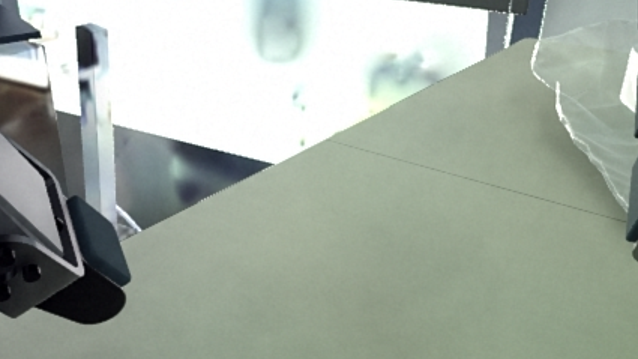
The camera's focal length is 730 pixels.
The distance between the lens and the point at 380,358 is 13.9 in.
The point at 538,87 appears at a camera distance of 28.9 in.
Comparing the point at 101,131 and the point at 144,161, the smaller distance from the camera belongs to the point at 101,131.
Looking through the camera, the point at 499,191 is about 20.6 in away.
Between the point at 380,358 and the point at 626,296, the distance is 5.9 in.
The point at 119,323 appears at a camera distance of 14.5 in.
The range from the camera to the point at 626,296 is 16.1 in.
The 3D distance between the point at 101,131 and the point at 119,323 comes to 42.1 in.
